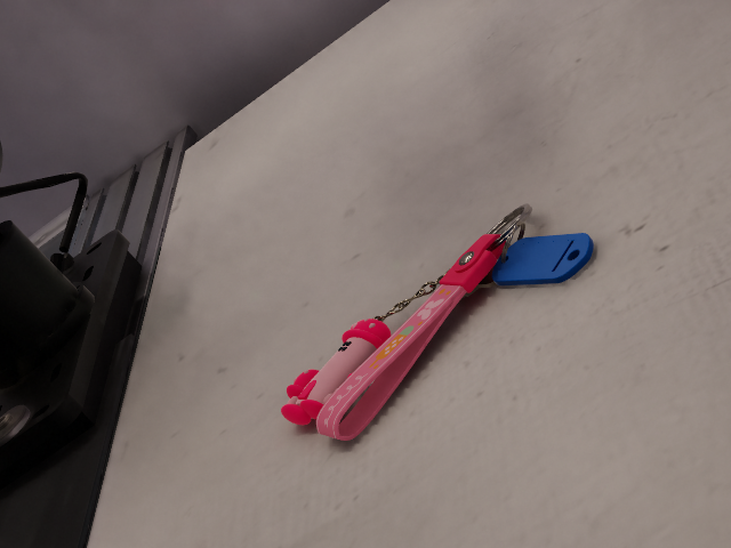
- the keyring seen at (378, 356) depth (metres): 0.599
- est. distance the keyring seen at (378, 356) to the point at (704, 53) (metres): 0.186
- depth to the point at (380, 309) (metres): 0.661
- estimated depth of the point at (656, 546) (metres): 0.427
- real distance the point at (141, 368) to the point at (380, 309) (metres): 0.182
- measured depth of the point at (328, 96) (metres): 0.946
